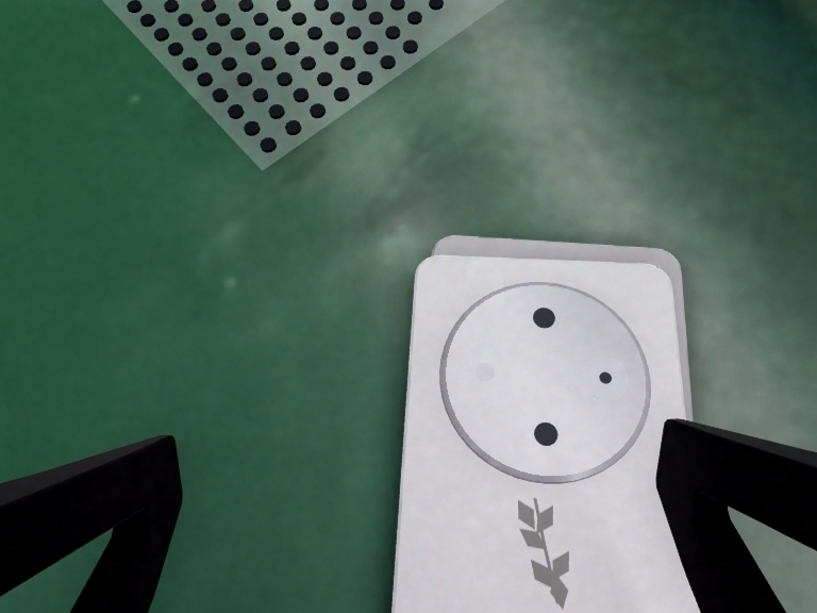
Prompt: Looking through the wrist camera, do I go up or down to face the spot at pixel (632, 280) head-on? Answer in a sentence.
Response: To point straight at the spot at pixel (632, 280), the robot's hand shifts in its camera picture up.

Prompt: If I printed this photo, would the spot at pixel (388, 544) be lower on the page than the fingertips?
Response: Yes.

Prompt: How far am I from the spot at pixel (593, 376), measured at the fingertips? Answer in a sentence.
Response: The spot at pixel (593, 376) lies roughly 6.8 centimetres from the fingertips.

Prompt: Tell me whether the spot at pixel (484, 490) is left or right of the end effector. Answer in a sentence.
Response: With the gripper as reference, the spot at pixel (484, 490) sits to the right.

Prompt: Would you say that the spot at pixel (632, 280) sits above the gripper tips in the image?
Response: Yes.

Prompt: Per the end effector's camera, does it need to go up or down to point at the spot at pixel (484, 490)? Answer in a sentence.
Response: To aim directly at the spot at pixel (484, 490), the end effector must shift, in its own camera frame, down.

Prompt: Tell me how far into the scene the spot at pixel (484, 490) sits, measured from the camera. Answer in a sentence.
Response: In camera coordinates, the spot at pixel (484, 490) has a depth of 15.8 centimetres.

